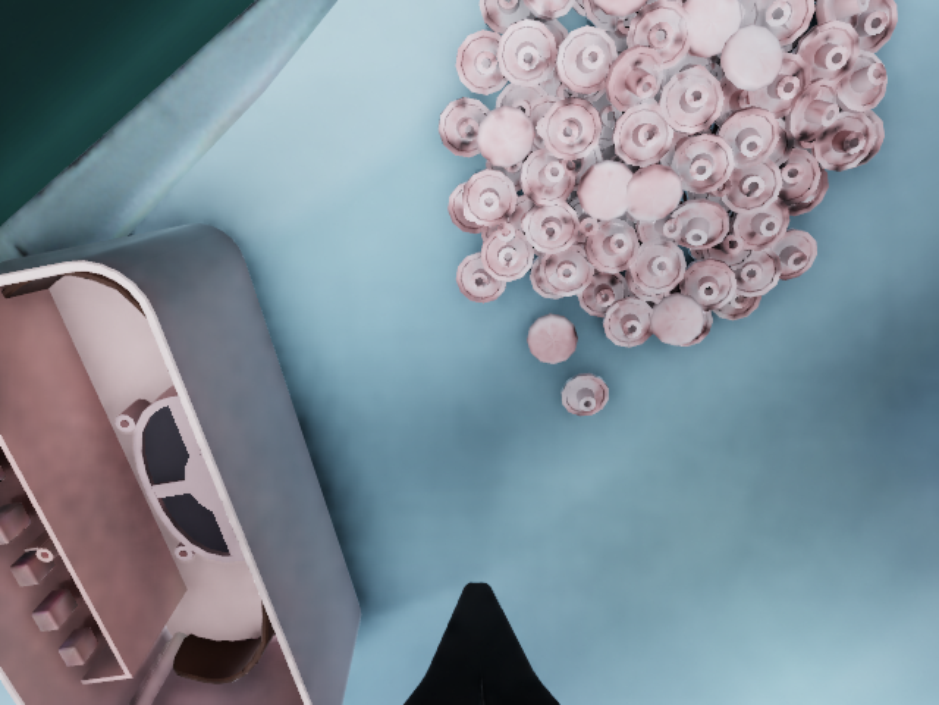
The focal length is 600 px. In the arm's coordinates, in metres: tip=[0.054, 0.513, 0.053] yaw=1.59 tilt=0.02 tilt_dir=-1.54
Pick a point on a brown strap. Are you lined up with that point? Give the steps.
Brown strap: at (192, 649)
Spot straight below the gripper: (478, 398)
Error right in the image ≈ -0.113 m
Error up in the image ≈ -0.106 m
Image right, in the arm's axes = (cos(yaw), sin(yaw)) = (cos(1.59), sin(1.59)) = (-0.019, 1.000)
Image up, in the arm's axes = (-sin(yaw), cos(yaw)) = (-1.000, -0.019)
Move = error right × image right + error up × image up = -0.113 × (-0.019, 1.000) + (-0.106) × (-1.000, -0.019) = (0.108, -0.111) m
Goal = tip + move = (0.054, 0.513) + (0.108, -0.111) = (0.162, 0.402) m
Length of the move = √(0.108² + (-0.111)²) = 0.155 m
Lined up (within 0.02 m)? 0.155 ≥ 0.02, so no
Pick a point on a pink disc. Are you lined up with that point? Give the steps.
Pink disc: at (593, 400)
Spot straight below the gripper: (478, 398)
Error right in the image ≈ 0.037 m
Error up in the image ≈ 0.004 m
Image right, in the arm's axes = (cos(yaw), sin(yaw)) = (cos(1.59), sin(1.59)) = (-0.019, 1.000)
Image up, in the arm's axes = (-sin(yaw), cos(yaw)) = (-1.000, -0.019)
Move = error right × image right + error up × image up = 0.037 × (-0.019, 1.000) + 0.004 × (-1.000, -0.019) = (-0.005, 0.037) m
Goal = tip + move = (0.054, 0.513) + (-0.005, 0.037) = (0.049, 0.550) m
Length of the move = √((-0.005)² + 0.037²) = 0.037 m
Lined up (within 0.02 m)? 0.037 ≥ 0.02, so no
